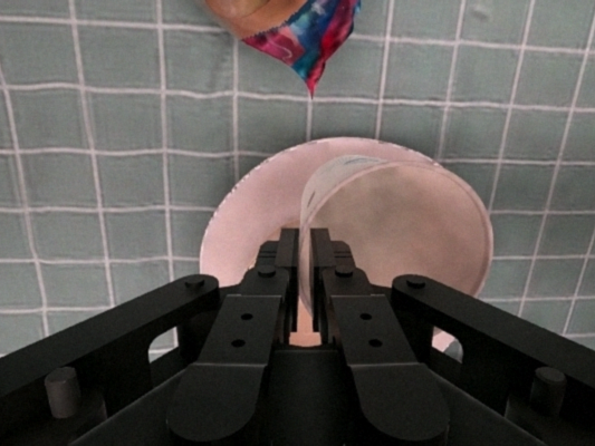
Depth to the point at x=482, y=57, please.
28 cm
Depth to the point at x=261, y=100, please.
27 cm
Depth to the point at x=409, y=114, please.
29 cm
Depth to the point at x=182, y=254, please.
31 cm
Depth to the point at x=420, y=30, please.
27 cm
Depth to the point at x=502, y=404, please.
9 cm
